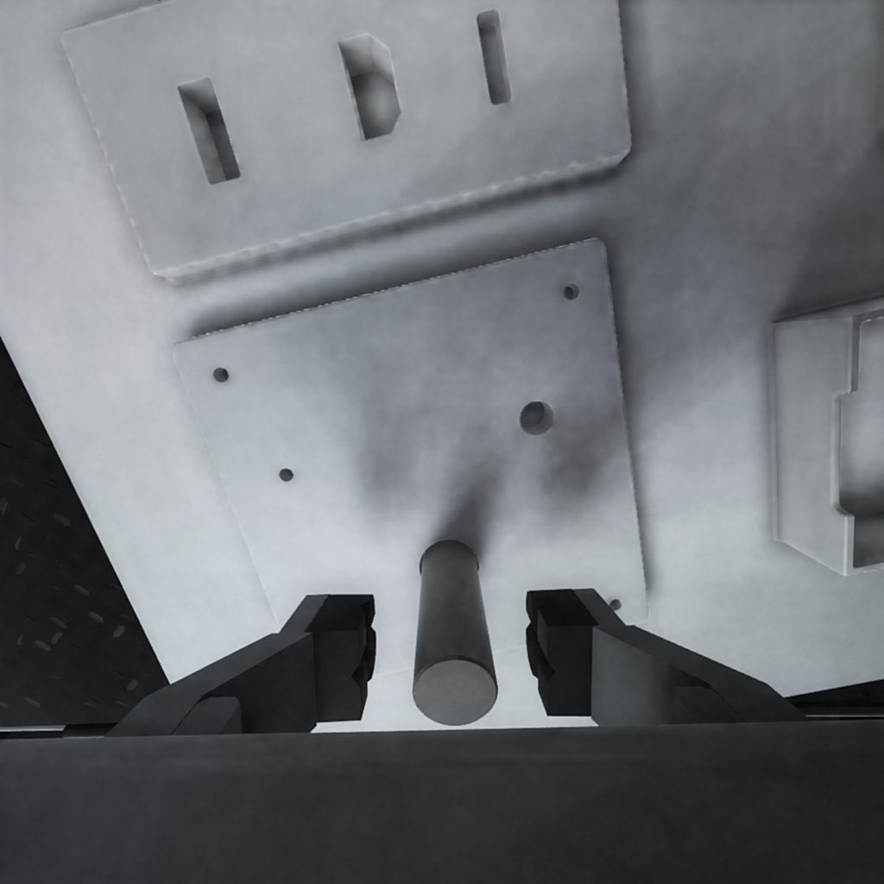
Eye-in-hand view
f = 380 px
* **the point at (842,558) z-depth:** 4 inches
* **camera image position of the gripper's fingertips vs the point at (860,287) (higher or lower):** lower
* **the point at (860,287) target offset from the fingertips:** 4 inches right, 3 inches up, 1 inch forward
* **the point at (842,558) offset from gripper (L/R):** 4 inches right
